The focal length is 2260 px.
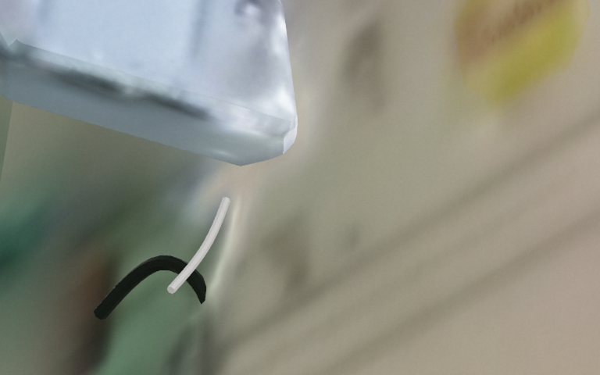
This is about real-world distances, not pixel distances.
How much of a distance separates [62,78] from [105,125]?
3.4 cm

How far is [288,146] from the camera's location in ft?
1.790

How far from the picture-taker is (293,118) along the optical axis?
1.745ft

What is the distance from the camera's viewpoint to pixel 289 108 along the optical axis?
53.2 centimetres

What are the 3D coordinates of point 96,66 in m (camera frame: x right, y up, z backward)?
(-0.047, 0.028, -0.517)

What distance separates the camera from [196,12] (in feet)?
1.745

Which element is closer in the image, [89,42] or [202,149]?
[89,42]

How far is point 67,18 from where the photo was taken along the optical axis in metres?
0.518

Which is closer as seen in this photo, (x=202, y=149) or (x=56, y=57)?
(x=56, y=57)

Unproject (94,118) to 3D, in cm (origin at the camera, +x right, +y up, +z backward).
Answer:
(-5.0, 1.7, -54.7)

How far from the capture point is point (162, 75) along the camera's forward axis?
0.522m

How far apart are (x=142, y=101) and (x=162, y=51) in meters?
0.013

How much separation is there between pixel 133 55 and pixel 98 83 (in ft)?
0.034

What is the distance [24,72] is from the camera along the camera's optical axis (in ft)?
1.707

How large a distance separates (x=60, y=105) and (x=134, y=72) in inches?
1.20

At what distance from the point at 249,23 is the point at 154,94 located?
3.1 centimetres

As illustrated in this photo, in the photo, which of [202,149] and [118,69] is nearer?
[118,69]

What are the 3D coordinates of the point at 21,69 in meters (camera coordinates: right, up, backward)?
(-0.064, 0.027, -0.519)

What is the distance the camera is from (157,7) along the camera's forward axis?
528mm

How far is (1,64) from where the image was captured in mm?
519
